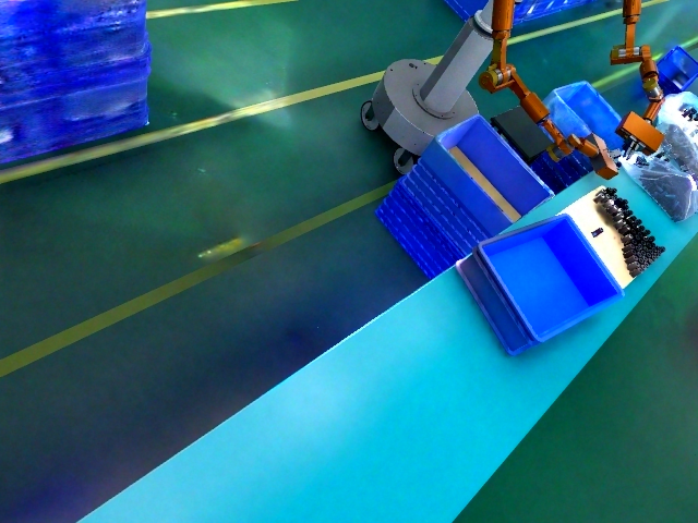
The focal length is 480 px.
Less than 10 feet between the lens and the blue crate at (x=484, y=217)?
Yep.
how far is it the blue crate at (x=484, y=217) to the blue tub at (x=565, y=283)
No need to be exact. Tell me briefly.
Best guess: 2 feet.
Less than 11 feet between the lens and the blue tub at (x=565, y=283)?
Yep.
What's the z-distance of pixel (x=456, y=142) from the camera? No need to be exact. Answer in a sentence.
The camera is 7 feet from pixel (x=456, y=142).
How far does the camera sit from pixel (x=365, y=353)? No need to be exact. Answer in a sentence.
It's roughly 4 feet from the lens.
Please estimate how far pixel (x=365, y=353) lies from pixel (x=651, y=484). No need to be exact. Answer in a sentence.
They're about 3 feet apart.
